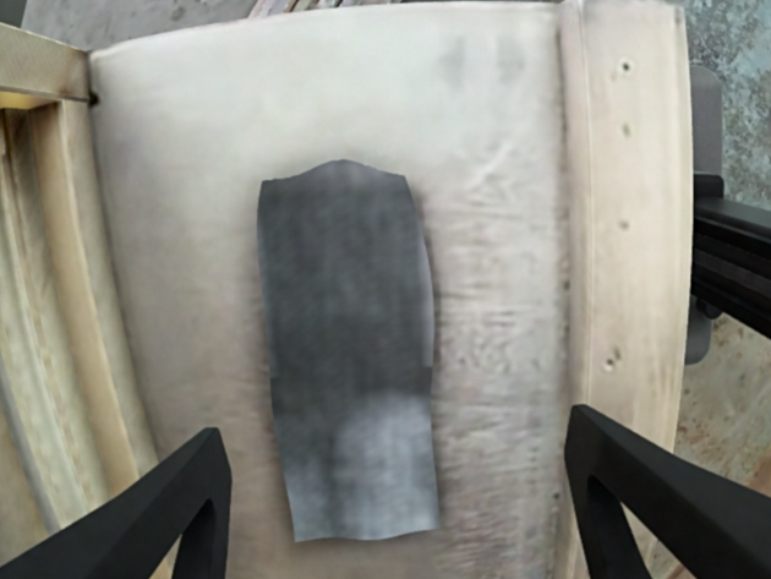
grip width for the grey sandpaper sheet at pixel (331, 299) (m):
0.05
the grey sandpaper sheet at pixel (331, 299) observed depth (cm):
16
